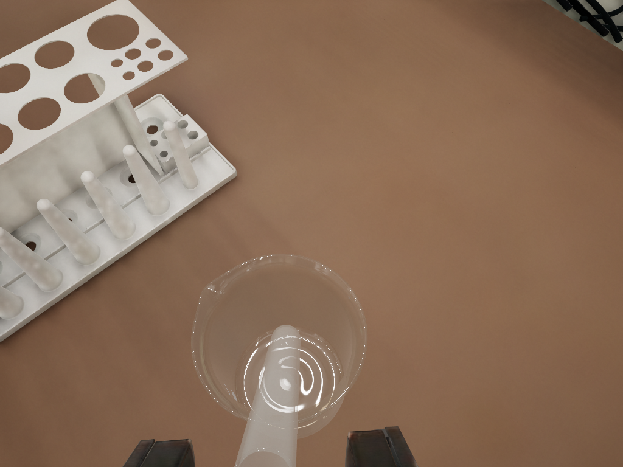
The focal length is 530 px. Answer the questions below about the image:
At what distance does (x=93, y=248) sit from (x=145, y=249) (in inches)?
1.29

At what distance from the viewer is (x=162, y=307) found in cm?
34.4

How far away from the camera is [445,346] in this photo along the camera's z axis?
0.331m

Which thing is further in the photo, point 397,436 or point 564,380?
point 564,380

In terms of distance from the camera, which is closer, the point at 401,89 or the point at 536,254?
the point at 536,254

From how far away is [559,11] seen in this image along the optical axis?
446 mm

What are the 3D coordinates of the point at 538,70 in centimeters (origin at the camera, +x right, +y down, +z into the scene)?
(18.6, -13.4, 43.2)

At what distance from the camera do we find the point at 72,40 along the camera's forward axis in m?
0.321

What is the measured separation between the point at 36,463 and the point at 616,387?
13.53 inches

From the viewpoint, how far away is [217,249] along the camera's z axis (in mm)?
363

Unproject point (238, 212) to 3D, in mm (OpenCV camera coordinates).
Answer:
(-52, -15, 376)

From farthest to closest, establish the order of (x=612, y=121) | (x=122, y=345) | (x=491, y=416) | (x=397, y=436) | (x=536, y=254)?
(x=612, y=121) → (x=536, y=254) → (x=122, y=345) → (x=491, y=416) → (x=397, y=436)

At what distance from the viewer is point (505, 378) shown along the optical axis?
0.321m

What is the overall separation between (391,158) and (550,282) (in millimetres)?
140

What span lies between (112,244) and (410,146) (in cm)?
22.7

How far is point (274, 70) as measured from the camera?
43.8cm

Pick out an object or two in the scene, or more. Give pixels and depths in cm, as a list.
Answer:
- translucent test tube (274, 395): 19.4 cm
- white test tube rack (75, 154): 35.7 cm

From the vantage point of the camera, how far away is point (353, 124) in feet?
1.350
